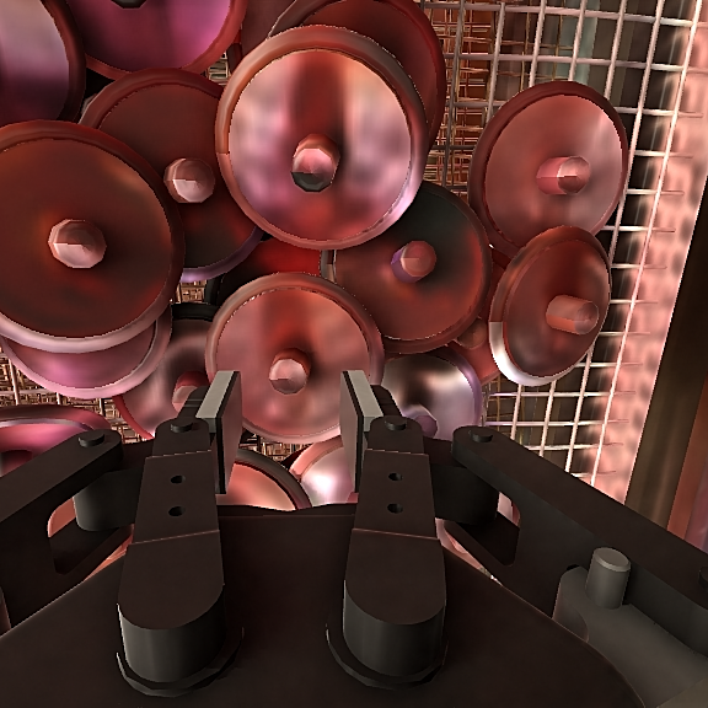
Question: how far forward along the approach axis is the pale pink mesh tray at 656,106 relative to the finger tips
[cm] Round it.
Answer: 8 cm

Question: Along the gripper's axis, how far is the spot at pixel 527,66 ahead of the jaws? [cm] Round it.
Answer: 13 cm

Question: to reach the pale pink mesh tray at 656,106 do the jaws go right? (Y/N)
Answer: Y

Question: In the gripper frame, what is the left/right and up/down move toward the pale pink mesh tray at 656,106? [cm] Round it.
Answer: right 15 cm / up 10 cm

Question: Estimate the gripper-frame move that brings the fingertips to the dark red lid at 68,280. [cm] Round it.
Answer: left 7 cm / up 4 cm / forward 1 cm

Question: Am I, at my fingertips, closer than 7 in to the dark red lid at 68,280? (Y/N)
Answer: Y

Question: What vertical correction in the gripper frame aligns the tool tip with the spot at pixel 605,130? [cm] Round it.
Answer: up 9 cm

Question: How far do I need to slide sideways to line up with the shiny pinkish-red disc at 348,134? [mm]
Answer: right 19 mm

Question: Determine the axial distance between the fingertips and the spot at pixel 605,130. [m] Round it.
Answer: 0.07 m

